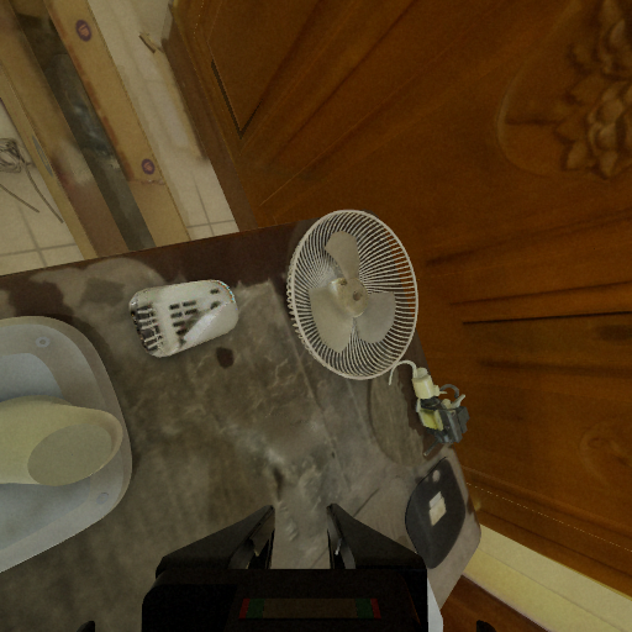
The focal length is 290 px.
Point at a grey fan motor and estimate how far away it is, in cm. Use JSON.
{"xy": [433, 412], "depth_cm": 42.9}
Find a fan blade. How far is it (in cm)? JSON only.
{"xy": [346, 303], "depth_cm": 35.1}
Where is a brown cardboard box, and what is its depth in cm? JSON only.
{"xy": [88, 54], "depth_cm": 56.3}
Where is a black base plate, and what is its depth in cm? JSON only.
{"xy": [443, 523], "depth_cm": 48.7}
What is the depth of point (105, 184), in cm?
72.3
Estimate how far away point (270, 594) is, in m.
0.074
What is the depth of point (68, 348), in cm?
20.0
